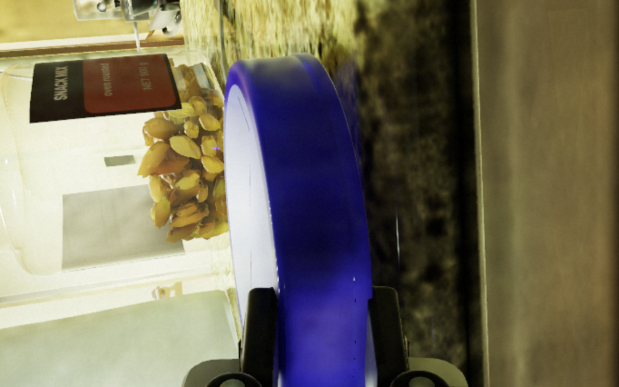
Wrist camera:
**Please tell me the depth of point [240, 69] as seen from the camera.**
It's roughly 19.4 cm from the lens.

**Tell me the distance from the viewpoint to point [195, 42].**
56.1 cm or so.

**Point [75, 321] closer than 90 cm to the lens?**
Yes.

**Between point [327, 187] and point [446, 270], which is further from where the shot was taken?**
Point [446, 270], by depth.

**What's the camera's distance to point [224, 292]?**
The camera is 58.0 cm from point [224, 292].

